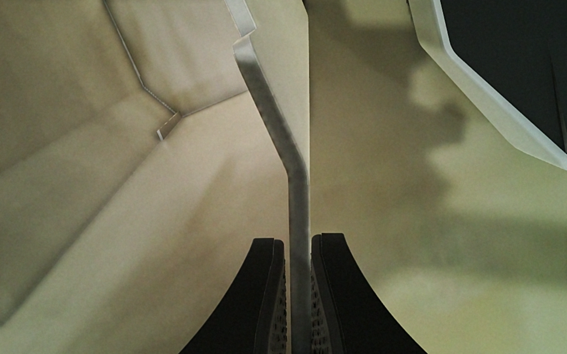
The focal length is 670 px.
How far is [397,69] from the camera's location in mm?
568

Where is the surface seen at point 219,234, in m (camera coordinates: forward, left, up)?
(0.257, 0.025, -0.022)

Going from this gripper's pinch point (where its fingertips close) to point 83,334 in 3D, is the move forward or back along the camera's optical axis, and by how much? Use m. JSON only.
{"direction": "forward", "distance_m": 0.080}

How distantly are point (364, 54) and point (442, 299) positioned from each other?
0.786 ft

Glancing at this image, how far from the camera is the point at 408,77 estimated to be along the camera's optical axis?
1.868 ft

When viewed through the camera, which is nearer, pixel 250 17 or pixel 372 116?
pixel 250 17

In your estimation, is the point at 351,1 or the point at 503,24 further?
the point at 351,1

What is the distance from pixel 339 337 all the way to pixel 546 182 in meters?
0.539

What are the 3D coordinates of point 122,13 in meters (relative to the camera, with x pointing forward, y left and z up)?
(0.550, 0.133, 0.135)

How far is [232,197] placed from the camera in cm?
29.5

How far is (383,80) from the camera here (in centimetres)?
57.0

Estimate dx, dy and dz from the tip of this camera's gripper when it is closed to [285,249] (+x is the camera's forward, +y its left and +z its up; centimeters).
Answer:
(7.6, 0.3, -0.4)

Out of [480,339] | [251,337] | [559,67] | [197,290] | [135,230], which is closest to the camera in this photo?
[251,337]

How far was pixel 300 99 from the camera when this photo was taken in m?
0.141

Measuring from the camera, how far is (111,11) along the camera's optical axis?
550 millimetres

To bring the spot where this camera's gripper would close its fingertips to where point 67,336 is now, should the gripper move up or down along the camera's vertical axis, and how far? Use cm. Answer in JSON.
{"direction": "down", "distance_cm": 3.5}

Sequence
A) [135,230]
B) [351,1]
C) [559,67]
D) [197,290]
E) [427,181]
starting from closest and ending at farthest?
[197,290], [135,230], [559,67], [351,1], [427,181]

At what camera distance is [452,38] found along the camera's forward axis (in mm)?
425

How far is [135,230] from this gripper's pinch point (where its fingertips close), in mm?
183

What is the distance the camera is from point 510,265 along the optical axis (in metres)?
0.612

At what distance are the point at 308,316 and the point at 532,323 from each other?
579 mm

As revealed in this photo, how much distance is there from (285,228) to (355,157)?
361mm

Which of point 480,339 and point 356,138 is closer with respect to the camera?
point 356,138

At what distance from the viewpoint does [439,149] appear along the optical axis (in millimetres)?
585

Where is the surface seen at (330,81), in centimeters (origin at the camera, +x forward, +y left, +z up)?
(57.2, -4.0, 8.2)

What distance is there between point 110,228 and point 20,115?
0.093 metres

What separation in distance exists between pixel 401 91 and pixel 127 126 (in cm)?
23.4
